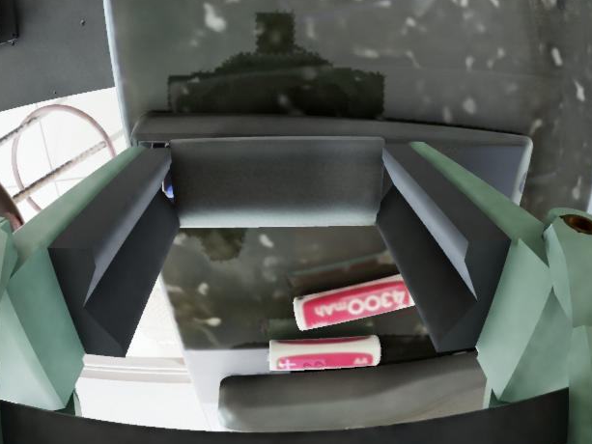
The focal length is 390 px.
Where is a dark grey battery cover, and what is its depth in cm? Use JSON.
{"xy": [198, 173], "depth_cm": 9.4}
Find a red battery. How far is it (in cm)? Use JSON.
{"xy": [375, 294], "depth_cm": 14.8}
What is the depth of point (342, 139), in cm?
9.2
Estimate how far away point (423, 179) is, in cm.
7.1
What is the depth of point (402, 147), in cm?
9.1
